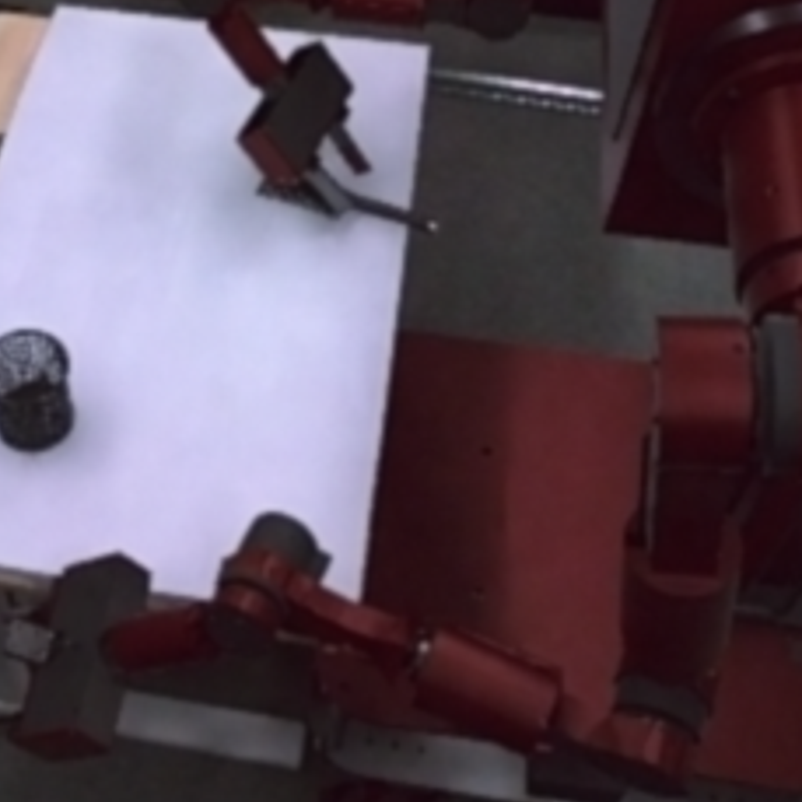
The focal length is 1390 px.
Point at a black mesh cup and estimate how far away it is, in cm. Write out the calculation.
Location: (50, 422)
Opposite edges: (21, 329), (30, 450)
Size in the image = √((30 - 21)² + (450 - 329)²) = 121 px
Physical size ≈ 12.4 cm
Depth = focal length × physical size / size in the image = 1390 × 12.4 / 121 = 142.4 cm
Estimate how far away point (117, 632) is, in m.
1.120
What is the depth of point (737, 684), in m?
1.571
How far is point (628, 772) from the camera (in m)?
1.011
